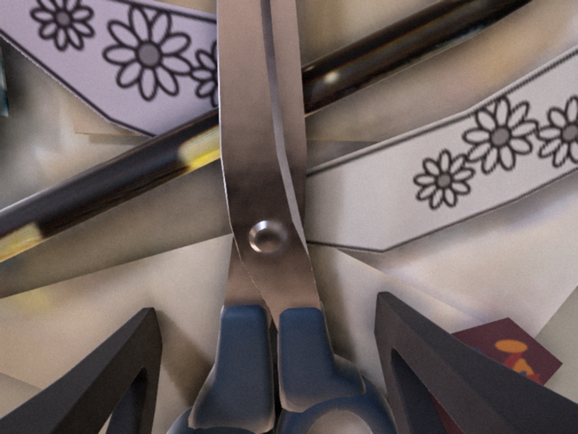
Distance from the fingertips to the spot at (367, 255): 3 cm.
Relative to the jaws and in their own frame, the spot at (469, 43) is 5 cm to the right, 7 cm up and 1 cm forward.
Laterally, the spot at (571, 35) lies away from the gripper tips by 7 cm to the right.
On the wrist cam picture, the spot at (571, 35) is away from where the fingers aim, vertically, by 7 cm up.
Measured along the approach axis, the fingertips are short of the spot at (571, 35) by 1 cm.
